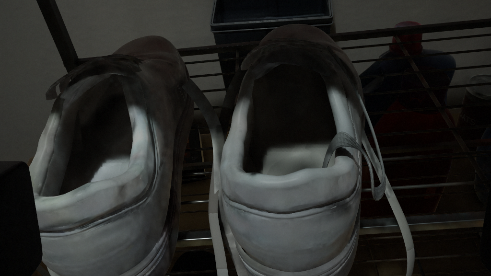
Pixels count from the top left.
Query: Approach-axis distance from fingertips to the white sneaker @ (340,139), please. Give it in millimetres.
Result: 123 millimetres
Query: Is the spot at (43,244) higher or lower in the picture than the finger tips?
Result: lower
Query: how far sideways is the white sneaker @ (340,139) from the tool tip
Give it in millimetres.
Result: right: 47 millimetres
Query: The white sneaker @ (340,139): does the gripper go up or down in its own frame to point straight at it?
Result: down
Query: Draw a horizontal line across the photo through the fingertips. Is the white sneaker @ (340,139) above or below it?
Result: above
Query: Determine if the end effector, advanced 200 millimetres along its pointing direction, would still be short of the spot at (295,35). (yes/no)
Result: yes
